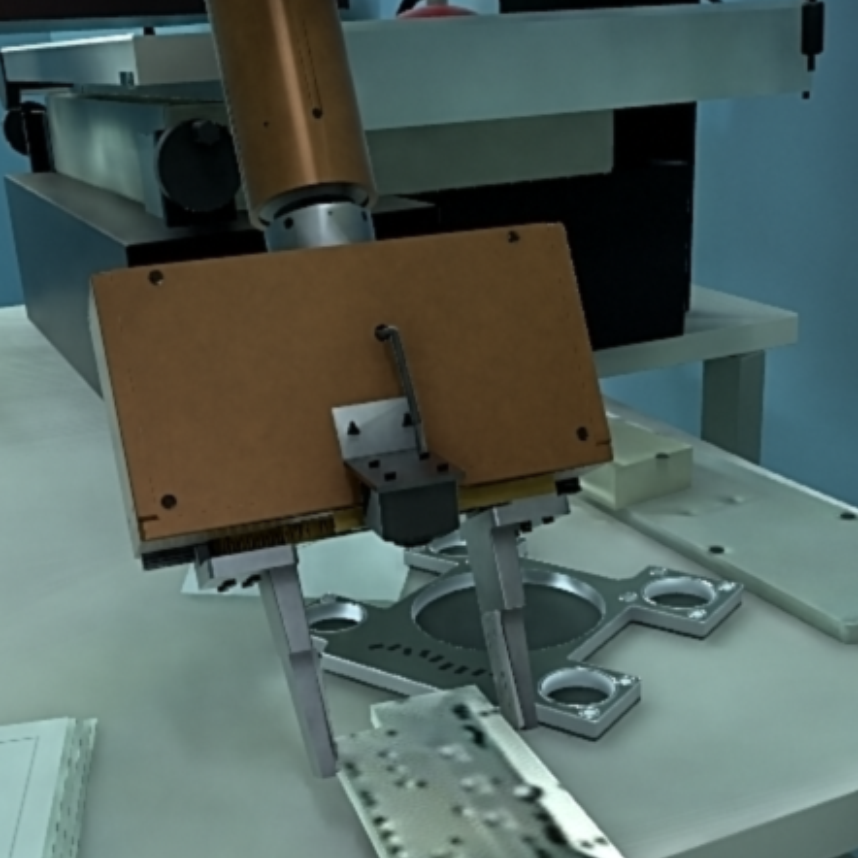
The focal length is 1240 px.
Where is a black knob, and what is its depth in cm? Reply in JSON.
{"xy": [200, 179], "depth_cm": 69.9}
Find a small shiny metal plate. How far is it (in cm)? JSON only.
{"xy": [515, 845], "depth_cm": 34.6}
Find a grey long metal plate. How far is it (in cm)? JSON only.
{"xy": [841, 561], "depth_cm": 54.9}
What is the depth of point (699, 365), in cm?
153.5
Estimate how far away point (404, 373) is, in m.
0.38
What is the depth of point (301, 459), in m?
0.38
